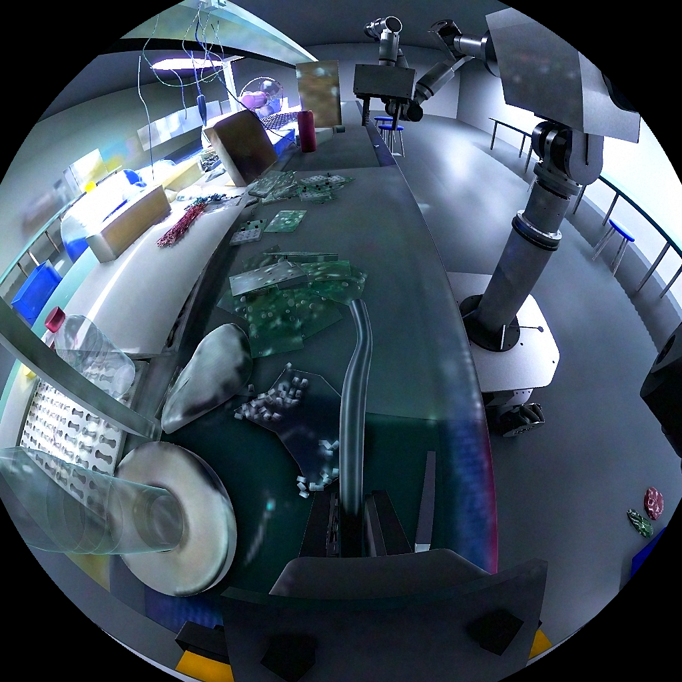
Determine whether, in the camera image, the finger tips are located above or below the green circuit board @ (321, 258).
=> Below.
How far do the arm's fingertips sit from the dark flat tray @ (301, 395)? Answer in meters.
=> 0.146 meters.
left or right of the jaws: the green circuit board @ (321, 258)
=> Left.
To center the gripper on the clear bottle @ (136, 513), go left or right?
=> Left.
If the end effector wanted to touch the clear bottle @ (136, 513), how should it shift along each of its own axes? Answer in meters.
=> 0.148 meters left, 0.039 meters down and 0.015 meters forward.
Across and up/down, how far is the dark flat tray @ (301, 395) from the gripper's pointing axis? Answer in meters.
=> 0.041 meters left and 0.039 meters up.
